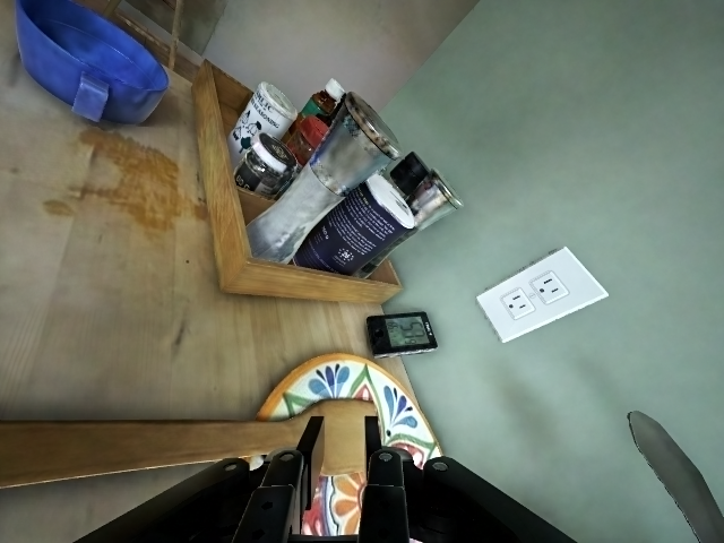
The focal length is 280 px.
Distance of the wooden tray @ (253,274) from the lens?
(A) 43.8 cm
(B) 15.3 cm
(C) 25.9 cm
(C)
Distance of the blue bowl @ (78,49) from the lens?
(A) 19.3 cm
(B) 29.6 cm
(B)
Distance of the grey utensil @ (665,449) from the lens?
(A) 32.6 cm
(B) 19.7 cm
(B)
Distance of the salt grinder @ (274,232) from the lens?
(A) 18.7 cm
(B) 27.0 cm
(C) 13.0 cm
(B)
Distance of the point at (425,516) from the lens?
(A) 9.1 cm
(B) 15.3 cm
(A)
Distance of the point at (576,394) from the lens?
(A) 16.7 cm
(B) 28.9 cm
(B)
